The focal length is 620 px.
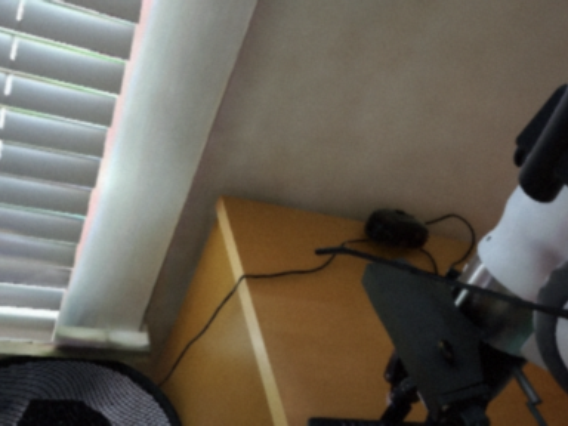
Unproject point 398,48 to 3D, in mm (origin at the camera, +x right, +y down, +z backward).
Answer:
(159, -228, -857)

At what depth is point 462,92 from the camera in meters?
0.928

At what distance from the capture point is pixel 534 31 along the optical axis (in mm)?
898

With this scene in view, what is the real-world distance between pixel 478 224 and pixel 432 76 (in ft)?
1.080

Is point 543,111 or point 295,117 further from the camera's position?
point 295,117

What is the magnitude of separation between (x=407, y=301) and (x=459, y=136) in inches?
22.34

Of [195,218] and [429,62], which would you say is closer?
[429,62]

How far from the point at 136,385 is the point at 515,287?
662mm

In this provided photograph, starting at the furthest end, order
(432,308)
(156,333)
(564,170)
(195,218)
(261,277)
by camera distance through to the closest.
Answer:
(156,333) > (195,218) > (261,277) > (432,308) > (564,170)

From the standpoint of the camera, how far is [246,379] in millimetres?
712

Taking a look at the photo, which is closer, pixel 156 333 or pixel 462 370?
pixel 462 370

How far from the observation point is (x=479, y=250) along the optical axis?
477 mm

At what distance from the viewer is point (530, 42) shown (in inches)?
35.68

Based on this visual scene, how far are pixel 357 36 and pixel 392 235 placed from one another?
29.7 centimetres

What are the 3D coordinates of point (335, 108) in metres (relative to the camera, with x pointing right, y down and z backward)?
(0.073, -0.150, -0.888)

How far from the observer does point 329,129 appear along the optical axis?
2.975 ft

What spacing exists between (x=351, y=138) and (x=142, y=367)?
55.4cm

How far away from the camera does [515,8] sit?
86.7 cm

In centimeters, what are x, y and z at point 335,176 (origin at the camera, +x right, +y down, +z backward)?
(7.9, -5.6, -96.1)

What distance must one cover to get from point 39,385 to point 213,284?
0.337 meters

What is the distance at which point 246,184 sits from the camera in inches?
36.48

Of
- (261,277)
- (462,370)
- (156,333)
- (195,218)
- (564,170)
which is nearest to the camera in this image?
(564,170)

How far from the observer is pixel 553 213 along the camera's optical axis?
1.377ft
